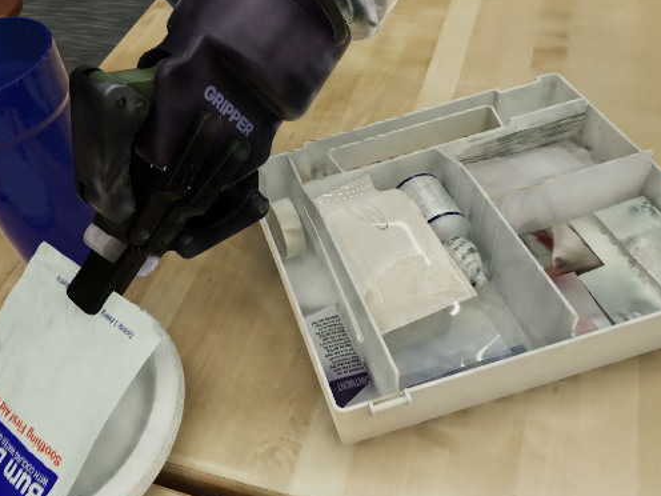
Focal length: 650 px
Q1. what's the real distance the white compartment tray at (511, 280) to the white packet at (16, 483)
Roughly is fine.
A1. 27 centimeters.

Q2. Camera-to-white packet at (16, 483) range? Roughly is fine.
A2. 27 centimeters.

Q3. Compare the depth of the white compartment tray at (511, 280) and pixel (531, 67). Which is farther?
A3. Pixel (531, 67).

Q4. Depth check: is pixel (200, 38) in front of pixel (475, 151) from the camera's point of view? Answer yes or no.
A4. Yes.

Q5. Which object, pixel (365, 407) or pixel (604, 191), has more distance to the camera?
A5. Pixel (604, 191).

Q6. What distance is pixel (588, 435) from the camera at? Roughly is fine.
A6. 33 centimeters.

